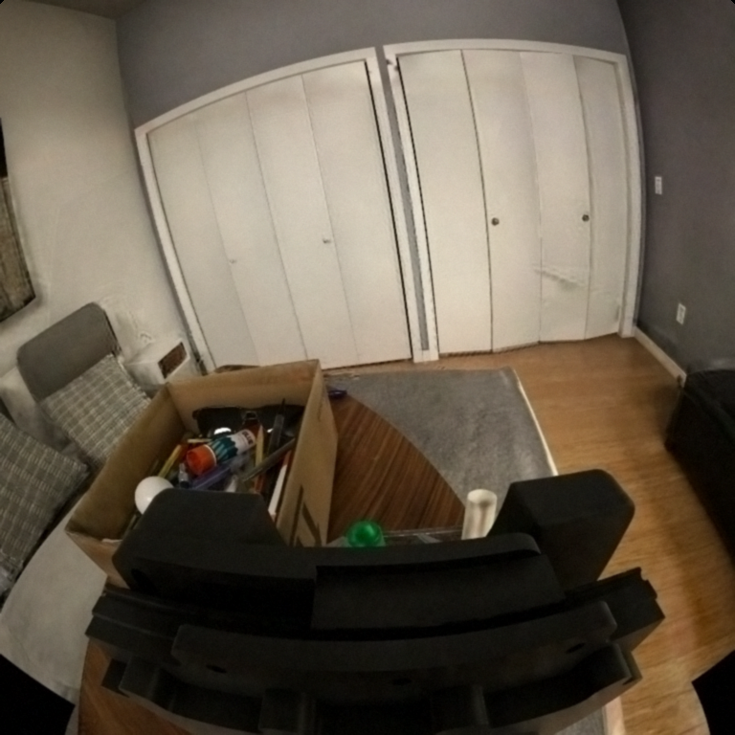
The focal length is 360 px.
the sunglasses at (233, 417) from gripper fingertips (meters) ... 0.266
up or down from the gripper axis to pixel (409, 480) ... down
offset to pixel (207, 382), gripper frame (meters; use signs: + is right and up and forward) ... [-0.192, -0.031, +0.245]
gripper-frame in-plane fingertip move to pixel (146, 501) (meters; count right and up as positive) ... [-0.201, -0.077]
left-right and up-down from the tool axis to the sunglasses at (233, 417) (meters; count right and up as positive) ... [-0.151, -0.058]
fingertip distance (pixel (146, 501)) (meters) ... 0.232
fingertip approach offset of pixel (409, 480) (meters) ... 0.171
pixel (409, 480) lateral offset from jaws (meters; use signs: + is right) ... +0.037
